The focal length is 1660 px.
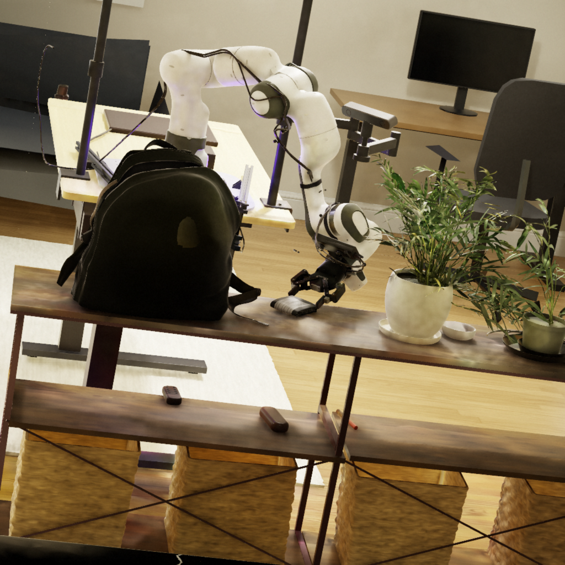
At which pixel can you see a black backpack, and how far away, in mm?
(179, 269), 4143 mm

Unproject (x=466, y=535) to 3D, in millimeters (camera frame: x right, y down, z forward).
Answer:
(573, 788, 5174)

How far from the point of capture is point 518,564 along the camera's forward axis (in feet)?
14.98

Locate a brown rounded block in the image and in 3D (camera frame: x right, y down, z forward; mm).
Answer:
(265, 414), at (-46, 357, 4503)

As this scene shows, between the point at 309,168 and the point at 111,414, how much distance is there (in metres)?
0.88

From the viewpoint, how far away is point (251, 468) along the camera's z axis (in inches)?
172.04

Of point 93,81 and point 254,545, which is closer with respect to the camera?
point 254,545

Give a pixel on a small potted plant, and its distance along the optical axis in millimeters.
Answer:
[540,333], 4392 millimeters

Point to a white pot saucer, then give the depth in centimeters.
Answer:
[385,326], 446.6 centimeters

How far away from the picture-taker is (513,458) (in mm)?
4532

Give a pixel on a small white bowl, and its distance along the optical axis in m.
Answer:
(462,329), 4.541 m

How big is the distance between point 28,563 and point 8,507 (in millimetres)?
312

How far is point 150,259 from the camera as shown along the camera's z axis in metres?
4.12

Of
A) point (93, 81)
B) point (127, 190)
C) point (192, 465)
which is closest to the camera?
point (127, 190)

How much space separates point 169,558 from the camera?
4.34 meters

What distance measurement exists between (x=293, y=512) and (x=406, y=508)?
723mm

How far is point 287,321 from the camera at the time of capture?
14.357ft

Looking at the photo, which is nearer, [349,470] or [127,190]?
[127,190]

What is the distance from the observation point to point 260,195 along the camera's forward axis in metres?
5.09

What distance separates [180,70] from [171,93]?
105 mm

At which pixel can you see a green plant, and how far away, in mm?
[420,313], 4339 mm

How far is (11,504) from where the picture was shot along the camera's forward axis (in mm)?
4589

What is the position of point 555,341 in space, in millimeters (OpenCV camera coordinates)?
(723, 156, 4402)
